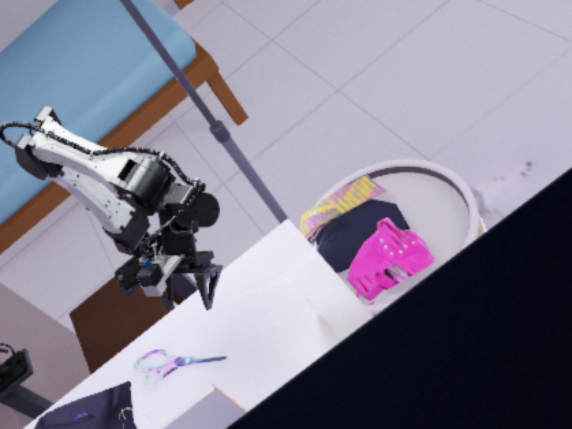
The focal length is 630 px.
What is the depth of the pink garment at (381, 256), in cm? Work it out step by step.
Real span ≈ 17.1 cm
Edges: (346, 277), (418, 235)
Span in the image = sqrt((418 - 346)^2 + (277 - 235)^2) = 83 px
Depth = focal length * real span / span in the image = 630 * 17.1 / 83 = 129.8 cm
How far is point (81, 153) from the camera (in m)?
1.073
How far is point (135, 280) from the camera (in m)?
1.447
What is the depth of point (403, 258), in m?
1.296
